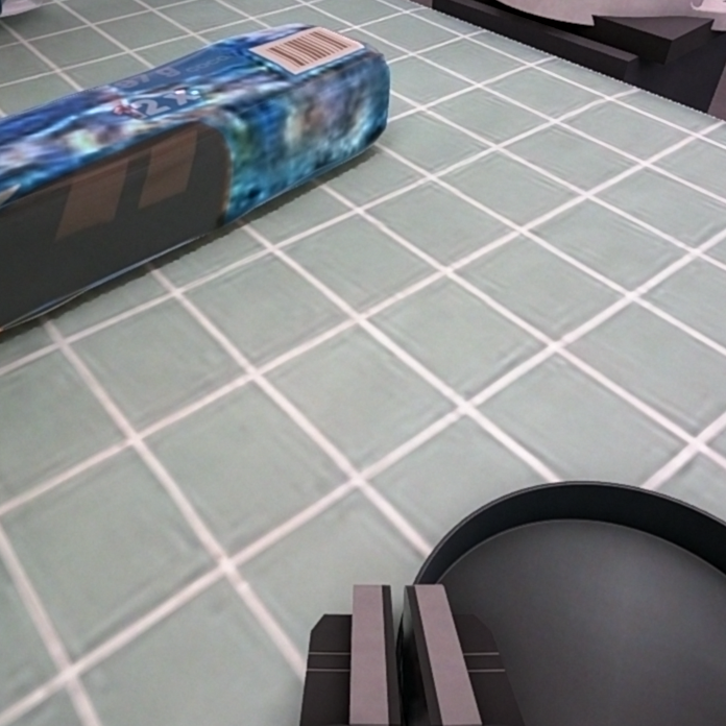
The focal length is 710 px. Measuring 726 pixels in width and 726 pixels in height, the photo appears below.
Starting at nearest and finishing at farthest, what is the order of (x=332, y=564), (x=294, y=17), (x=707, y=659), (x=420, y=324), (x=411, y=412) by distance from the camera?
(x=707, y=659)
(x=332, y=564)
(x=411, y=412)
(x=420, y=324)
(x=294, y=17)

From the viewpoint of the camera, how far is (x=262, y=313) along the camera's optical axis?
22.5cm

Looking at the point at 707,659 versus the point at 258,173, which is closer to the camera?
the point at 707,659

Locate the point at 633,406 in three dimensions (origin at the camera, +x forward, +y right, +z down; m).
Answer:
(0.201, 0.076, 0.012)

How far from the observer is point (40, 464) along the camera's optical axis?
18.2 centimetres

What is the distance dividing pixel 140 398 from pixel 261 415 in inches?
1.38

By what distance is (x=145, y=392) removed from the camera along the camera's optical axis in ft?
0.658

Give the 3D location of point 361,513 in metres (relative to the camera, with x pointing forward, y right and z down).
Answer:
(0.174, 0.000, 0.037)

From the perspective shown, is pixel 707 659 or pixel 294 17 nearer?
pixel 707 659

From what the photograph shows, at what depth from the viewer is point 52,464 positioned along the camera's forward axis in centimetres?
18.2

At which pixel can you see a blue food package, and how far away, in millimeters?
(103, 208), 210 millimeters

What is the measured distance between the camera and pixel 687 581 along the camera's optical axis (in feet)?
0.499

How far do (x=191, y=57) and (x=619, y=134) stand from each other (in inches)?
7.29

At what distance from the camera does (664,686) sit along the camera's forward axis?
137 mm

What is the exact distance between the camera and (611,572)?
0.154 metres

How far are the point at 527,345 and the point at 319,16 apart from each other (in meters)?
0.285

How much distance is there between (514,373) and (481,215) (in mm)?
83

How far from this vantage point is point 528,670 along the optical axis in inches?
5.48
